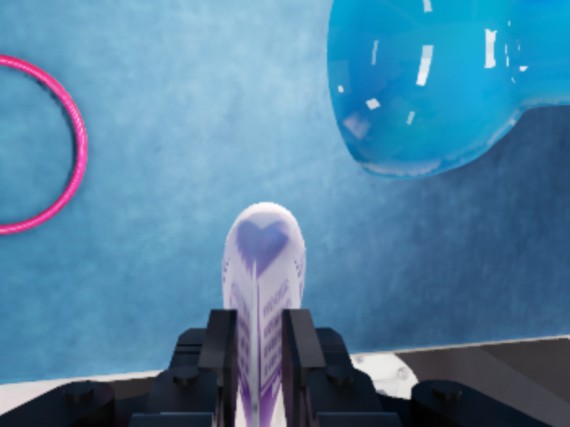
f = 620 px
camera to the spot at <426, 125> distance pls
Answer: Depth: 26.0cm.
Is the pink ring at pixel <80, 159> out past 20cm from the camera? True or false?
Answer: True
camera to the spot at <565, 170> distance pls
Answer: 55.4cm or so.
